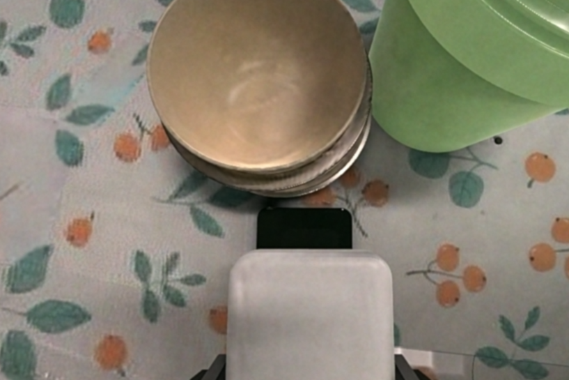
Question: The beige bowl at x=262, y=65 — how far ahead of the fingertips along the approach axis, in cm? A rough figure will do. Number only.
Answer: 6

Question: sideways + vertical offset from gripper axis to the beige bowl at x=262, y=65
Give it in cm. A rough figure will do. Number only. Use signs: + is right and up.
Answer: -4, 18

